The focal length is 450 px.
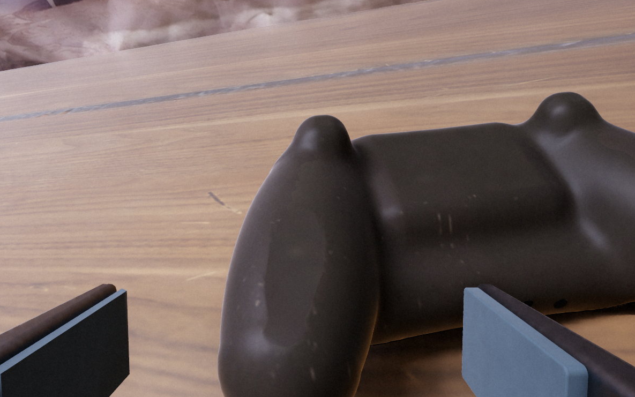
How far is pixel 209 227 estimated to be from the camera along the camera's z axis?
0.236 meters

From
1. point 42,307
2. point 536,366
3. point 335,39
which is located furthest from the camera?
point 335,39

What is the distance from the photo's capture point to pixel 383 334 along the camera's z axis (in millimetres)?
130

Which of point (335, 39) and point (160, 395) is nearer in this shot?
point (160, 395)

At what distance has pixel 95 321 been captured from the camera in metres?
0.089

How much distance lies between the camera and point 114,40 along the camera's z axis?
765 millimetres

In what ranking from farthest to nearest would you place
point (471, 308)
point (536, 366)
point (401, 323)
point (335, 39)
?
point (335, 39), point (401, 323), point (471, 308), point (536, 366)

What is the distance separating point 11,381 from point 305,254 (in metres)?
0.060

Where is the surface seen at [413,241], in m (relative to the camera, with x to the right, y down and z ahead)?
(0.029, 0.013, 0.137)

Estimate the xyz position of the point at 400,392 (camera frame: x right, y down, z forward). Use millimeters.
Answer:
(25, 59, 136)

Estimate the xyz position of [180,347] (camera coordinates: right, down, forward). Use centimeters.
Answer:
(-5.2, 5.7, 16.9)

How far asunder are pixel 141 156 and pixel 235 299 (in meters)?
0.268

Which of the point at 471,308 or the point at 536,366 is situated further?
the point at 471,308

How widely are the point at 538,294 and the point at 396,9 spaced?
0.531m

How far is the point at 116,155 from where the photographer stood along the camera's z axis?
35.1 cm

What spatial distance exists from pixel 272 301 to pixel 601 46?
0.355m

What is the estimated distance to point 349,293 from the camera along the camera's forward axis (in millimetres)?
103

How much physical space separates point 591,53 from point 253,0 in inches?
18.69

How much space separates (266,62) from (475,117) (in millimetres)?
282

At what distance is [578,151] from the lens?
14.9cm

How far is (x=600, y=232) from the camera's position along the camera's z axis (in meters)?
0.139

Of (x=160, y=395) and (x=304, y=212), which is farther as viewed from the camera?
(x=160, y=395)

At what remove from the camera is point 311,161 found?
0.450 feet
